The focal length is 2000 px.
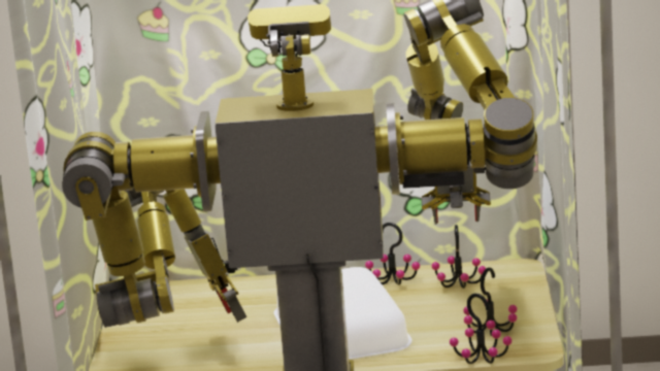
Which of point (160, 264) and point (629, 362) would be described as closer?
point (160, 264)

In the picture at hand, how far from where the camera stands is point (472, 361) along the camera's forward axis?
4131mm

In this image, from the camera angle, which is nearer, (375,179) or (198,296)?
(375,179)

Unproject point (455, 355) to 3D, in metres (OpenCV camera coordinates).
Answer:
(0.263, 0.355, 4.184)

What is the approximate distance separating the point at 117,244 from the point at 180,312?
0.617m

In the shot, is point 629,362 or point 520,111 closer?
point 520,111

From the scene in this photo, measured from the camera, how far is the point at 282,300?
151.86 inches

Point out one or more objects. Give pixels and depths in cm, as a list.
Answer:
- black hook [407, 257]: 462.9 cm

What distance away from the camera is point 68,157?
381.8 centimetres

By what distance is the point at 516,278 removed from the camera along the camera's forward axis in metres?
4.562

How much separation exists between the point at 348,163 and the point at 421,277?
925 millimetres

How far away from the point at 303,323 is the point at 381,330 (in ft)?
1.229

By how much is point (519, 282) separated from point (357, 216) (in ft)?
2.841

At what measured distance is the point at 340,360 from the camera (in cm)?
389.5

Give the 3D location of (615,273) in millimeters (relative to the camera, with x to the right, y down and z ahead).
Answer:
(549, 170, 3842)

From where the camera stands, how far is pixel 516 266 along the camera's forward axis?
4635 millimetres

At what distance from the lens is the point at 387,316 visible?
166.07 inches

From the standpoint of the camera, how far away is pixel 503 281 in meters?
4.550
